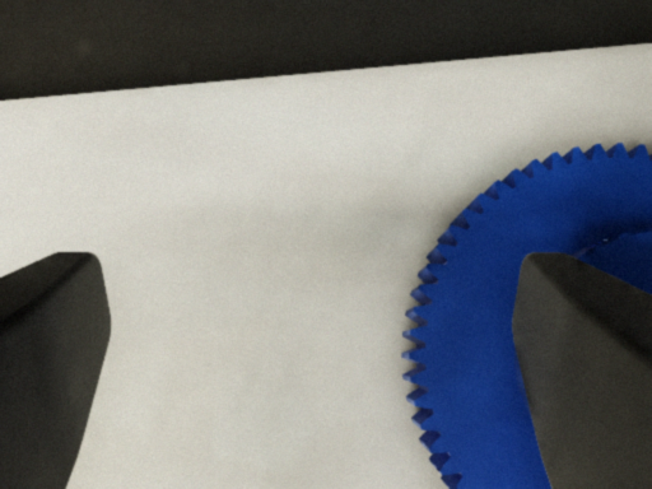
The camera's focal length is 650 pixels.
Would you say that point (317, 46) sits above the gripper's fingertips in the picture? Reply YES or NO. YES.
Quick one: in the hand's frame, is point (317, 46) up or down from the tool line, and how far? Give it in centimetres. up 1.6
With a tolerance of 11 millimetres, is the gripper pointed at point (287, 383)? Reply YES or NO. NO.
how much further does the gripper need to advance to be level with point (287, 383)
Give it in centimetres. 1.7
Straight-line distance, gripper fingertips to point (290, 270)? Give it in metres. 0.031
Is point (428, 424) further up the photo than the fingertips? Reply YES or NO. NO.
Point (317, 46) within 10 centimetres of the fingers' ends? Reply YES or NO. YES.
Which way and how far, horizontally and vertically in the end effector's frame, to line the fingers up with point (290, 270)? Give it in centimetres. left 0.4; down 1.3
